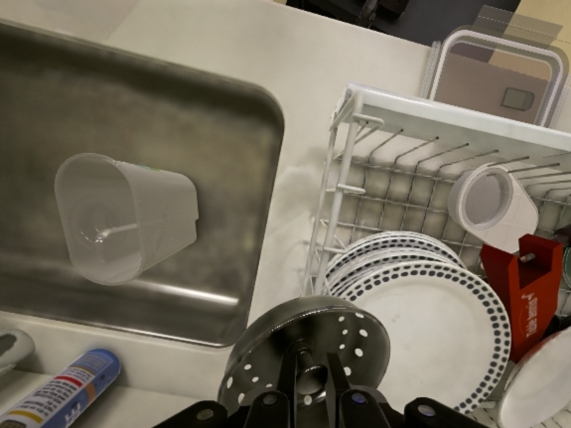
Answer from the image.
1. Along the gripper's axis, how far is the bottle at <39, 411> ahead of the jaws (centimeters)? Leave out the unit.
17.5
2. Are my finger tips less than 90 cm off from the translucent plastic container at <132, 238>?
yep
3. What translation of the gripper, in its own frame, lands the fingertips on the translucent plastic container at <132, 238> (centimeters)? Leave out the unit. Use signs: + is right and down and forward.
[-29.6, -8.5, 27.0]
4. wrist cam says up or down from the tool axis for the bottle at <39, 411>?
down
